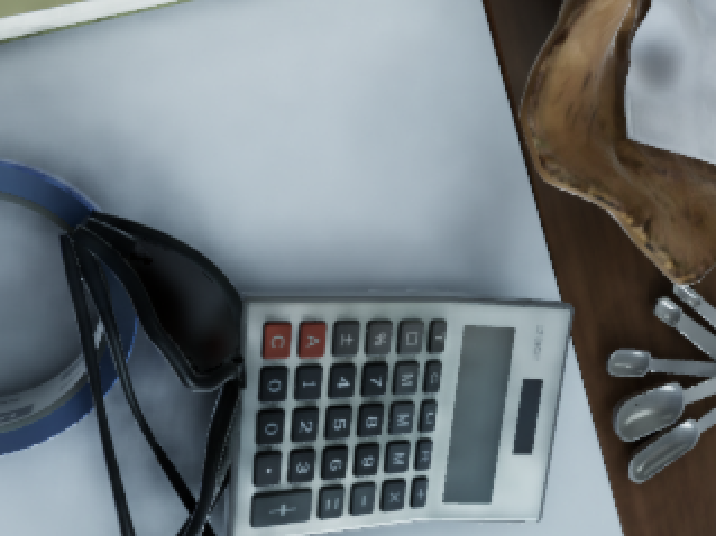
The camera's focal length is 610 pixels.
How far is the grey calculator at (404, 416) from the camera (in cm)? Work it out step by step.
Physical span ≈ 14.0 cm
Opposite edges: (240, 419), (558, 415)
Span in the image = sqrt((558 - 240)^2 + (419 - 415)^2) = 318 px
Depth = focal length * physical span / span in the image = 610 * 14.0 / 318 = 26.9 cm
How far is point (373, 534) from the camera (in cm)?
28.4
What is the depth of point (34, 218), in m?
0.21
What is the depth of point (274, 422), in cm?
23.9
